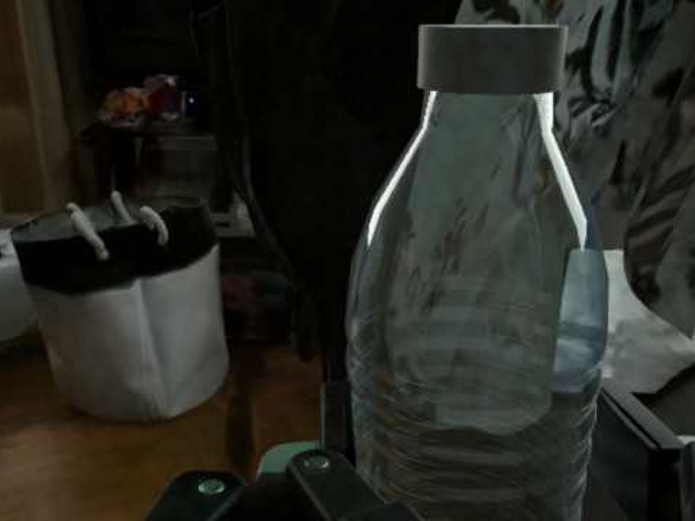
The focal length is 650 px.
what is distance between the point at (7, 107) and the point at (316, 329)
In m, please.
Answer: It comes to 1.517 m.
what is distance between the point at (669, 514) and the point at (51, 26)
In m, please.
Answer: It comes to 1.914 m.
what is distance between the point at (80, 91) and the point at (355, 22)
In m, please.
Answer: It comes to 1.460 m.
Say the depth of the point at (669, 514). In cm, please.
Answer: I'd say 12.4 cm.
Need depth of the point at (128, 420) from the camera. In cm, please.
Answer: It's roughly 137.6 cm from the lens.
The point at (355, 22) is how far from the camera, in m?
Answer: Around 0.483 m.
